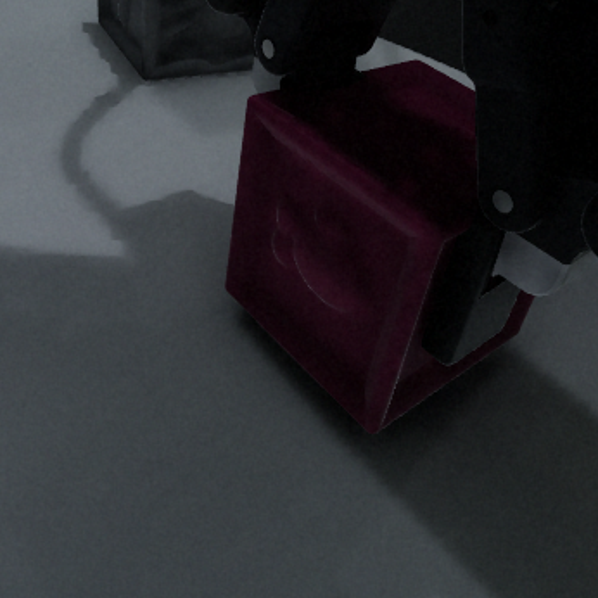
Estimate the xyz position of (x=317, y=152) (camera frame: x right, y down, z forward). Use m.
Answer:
(0.004, -0.028, 0.129)

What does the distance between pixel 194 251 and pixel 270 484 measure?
0.071 m

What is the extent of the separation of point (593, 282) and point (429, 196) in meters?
0.104

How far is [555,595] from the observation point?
0.137 metres

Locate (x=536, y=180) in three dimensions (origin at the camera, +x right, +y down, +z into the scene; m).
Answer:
(0.037, -0.018, 0.104)

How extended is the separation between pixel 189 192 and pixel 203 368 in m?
0.067

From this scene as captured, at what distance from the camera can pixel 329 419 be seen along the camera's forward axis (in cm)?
15.9

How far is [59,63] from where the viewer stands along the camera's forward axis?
0.256m

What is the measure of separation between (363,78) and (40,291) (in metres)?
0.092

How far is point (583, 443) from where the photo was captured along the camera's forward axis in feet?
0.535

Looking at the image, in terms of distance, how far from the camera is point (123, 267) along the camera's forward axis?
184mm

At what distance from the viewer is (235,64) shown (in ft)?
0.879

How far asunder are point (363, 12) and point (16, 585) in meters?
0.121

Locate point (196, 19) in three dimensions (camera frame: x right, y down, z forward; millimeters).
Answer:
(-38, -103, 249)

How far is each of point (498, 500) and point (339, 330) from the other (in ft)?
0.156

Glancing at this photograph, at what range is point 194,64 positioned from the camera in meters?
0.259

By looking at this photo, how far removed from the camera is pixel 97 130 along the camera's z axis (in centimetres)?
22.7

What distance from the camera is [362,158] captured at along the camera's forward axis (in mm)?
132
